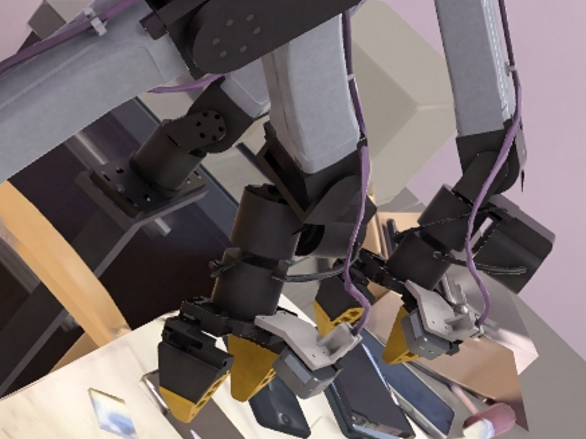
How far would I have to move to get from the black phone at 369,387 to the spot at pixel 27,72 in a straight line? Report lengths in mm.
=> 651 mm
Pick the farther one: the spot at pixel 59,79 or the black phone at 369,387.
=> the black phone at 369,387
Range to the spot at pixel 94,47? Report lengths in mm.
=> 784 mm
